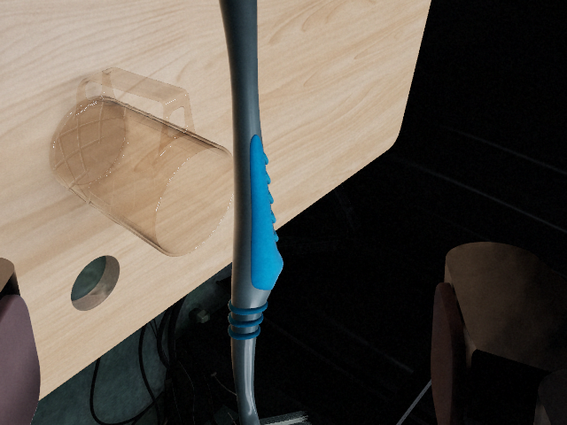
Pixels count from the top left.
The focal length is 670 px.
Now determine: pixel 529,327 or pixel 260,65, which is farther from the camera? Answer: Pixel 260,65.
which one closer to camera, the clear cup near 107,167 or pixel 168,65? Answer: The clear cup near 107,167.
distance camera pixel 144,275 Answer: 59.0 cm.
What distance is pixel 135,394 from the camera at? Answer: 193.8 cm.
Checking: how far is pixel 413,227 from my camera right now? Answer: 203.7 cm.
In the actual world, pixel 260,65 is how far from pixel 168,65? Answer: 11.9 cm.
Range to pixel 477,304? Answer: 13.3 cm.
